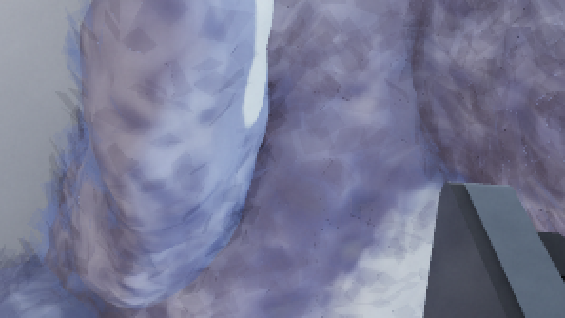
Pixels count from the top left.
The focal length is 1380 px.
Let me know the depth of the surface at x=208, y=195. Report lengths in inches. From where the picture was taken, the surface at x=208, y=195 is about 8.5 inches away.
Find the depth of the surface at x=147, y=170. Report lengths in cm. The range from the camera to the surface at x=147, y=170 is 20.3 centimeters.
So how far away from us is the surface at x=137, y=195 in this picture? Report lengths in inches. From the viewpoint of this photo, the surface at x=137, y=195 is 8.2 inches away.
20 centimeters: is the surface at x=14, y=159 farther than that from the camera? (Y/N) Y
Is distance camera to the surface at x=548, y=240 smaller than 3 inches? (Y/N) N
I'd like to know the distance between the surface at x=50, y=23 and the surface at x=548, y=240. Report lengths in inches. The 3D distance between the surface at x=50, y=23 and the surface at x=548, y=240 comes to 8.5 inches.
